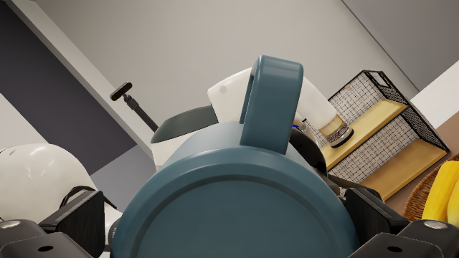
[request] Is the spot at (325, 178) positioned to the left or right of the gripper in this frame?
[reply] right
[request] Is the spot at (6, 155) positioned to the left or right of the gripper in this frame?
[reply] left
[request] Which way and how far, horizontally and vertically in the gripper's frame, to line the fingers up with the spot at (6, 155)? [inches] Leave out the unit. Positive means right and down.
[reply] -11.2, 1.5
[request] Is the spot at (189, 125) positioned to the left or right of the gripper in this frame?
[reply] left
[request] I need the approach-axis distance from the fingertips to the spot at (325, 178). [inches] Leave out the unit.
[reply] 5.7
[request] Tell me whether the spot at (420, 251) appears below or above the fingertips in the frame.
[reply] below
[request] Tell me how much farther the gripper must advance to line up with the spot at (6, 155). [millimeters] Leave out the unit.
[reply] 346
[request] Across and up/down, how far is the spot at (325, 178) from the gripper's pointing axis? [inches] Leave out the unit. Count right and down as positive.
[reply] 3.0, 0.9
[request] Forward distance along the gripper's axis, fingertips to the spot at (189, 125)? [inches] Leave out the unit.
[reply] 10.9
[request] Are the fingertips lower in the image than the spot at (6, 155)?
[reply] yes
